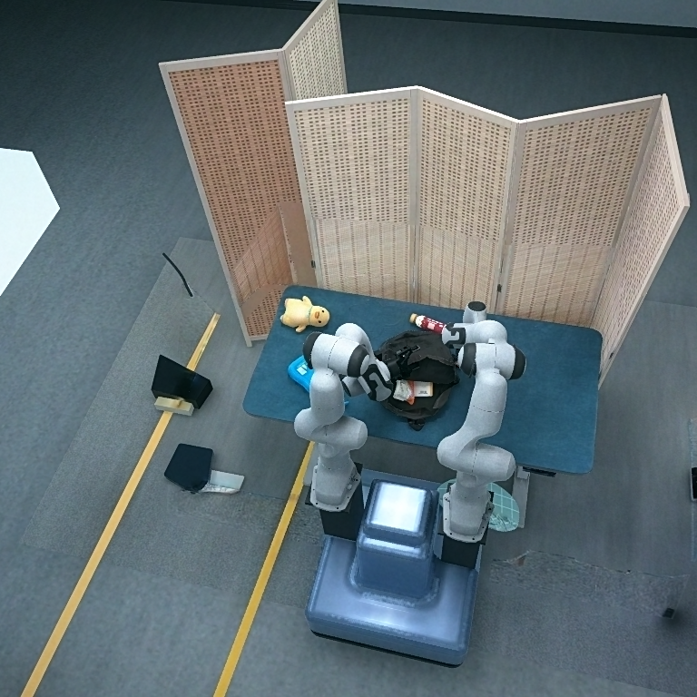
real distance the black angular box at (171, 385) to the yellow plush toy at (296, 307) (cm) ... 108
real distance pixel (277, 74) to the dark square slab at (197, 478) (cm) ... 192
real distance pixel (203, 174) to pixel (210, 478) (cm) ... 147
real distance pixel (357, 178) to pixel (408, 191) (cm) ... 23
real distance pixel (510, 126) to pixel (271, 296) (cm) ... 172
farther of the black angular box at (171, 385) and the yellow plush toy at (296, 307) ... black angular box
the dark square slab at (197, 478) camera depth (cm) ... 363
